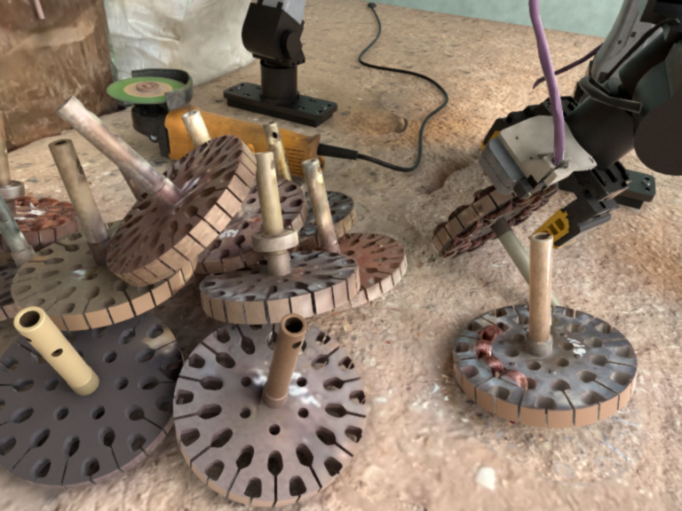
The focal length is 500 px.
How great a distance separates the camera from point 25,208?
1.772 ft

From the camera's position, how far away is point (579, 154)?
39.9 cm

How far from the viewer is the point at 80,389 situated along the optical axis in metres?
0.345

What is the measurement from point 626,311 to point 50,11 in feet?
2.699

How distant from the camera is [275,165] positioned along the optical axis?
1.704 ft

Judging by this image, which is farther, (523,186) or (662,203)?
(662,203)

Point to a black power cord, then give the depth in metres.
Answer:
[340,154], 0.667 metres

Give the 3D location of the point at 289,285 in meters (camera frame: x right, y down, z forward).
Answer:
(-0.040, 0.023, 0.386)

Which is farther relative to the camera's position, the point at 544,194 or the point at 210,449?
the point at 544,194

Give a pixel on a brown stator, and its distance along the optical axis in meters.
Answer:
(190, 187), 0.375 meters

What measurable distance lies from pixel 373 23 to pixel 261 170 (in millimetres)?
1287

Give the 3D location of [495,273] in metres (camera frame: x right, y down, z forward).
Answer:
(0.169, 0.020, 0.546)

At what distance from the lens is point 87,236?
38.8cm

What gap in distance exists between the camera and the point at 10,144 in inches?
27.95

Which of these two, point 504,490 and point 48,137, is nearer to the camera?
point 504,490

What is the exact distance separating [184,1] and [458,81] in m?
0.578

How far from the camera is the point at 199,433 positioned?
33.3cm

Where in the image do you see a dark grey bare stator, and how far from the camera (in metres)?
(76, 390), 0.347 metres

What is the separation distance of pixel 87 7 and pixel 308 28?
2.517 ft

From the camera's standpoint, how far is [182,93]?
0.659 meters
